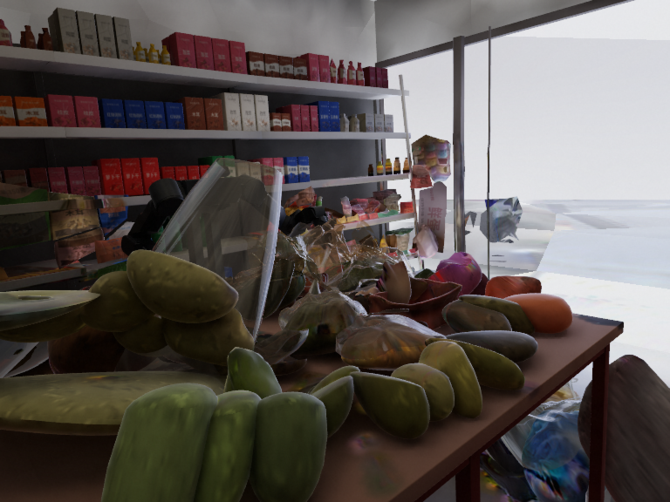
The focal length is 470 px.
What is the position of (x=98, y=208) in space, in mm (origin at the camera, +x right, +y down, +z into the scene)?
(-1264, -226, 2506)

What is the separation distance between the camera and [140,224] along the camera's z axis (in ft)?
6.787

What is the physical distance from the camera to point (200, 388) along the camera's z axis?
2.546ft

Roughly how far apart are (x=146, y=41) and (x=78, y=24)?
59.6 cm

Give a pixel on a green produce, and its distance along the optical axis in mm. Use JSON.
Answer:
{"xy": [168, 434], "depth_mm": 666}

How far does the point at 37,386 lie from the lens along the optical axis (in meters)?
0.899

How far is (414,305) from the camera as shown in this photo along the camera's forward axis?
1404 mm

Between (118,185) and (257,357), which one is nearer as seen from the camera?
(257,357)

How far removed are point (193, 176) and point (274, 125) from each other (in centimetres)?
72.4

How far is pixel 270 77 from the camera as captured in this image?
319.4 cm

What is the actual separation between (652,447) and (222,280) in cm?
136.2

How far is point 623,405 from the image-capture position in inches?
57.65

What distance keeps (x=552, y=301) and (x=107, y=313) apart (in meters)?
1.198

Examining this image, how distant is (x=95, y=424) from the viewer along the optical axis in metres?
0.806

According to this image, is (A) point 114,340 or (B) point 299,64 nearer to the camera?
(A) point 114,340

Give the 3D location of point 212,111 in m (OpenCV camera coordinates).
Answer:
(-0.782, -0.888, 2.999)

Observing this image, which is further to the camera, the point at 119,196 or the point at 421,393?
the point at 119,196

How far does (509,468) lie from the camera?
1.998 m
